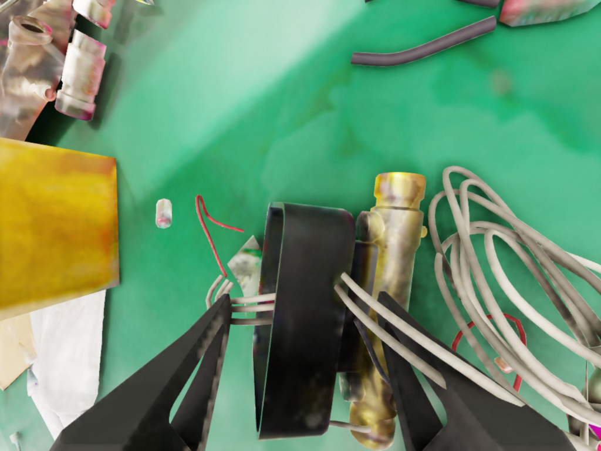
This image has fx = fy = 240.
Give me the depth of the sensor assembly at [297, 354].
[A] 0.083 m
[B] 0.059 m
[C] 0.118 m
C
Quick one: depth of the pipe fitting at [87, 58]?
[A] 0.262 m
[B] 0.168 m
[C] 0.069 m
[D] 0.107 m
A
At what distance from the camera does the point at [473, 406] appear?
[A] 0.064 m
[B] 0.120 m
A
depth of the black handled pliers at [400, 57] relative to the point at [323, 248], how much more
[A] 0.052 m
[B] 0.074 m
A
